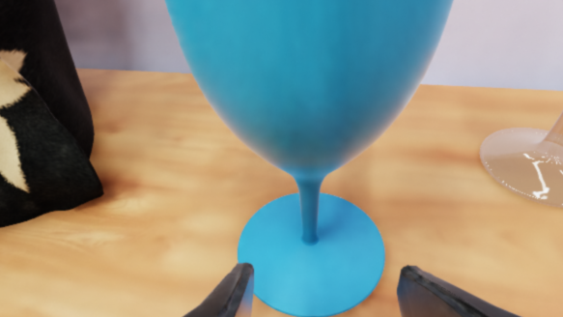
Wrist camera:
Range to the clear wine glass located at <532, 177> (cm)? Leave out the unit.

21.0

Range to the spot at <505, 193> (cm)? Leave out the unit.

21.1

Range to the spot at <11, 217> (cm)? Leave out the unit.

21.1

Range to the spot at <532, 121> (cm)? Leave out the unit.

26.0

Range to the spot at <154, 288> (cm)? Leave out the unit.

18.0

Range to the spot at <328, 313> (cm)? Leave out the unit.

16.2

